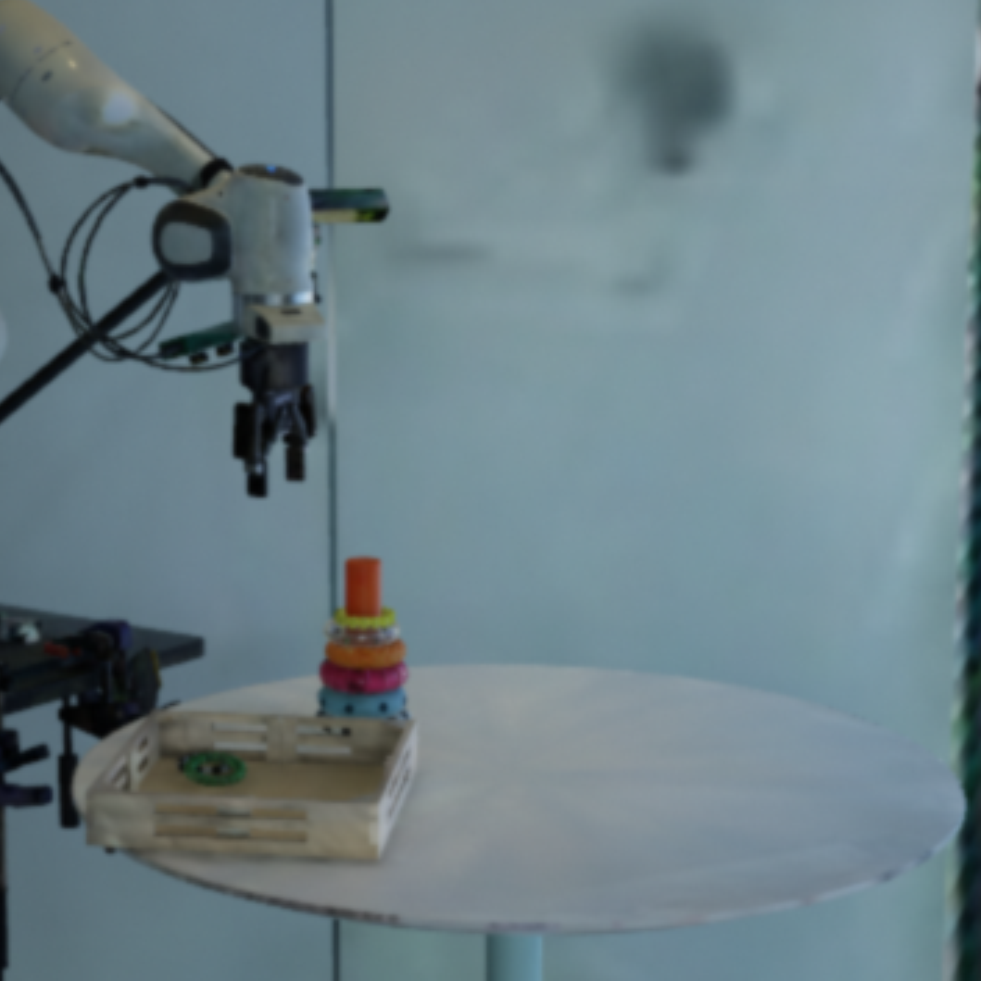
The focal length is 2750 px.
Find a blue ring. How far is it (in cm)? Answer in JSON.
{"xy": [390, 704], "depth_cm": 296.1}
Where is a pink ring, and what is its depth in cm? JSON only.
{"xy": [371, 682], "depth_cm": 295.1}
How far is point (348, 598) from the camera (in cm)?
297.0
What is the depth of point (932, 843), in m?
2.632
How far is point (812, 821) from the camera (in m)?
2.699
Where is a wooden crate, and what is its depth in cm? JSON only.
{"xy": [304, 815], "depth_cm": 269.5}
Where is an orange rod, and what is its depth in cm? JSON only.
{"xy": [359, 573], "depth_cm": 295.7}
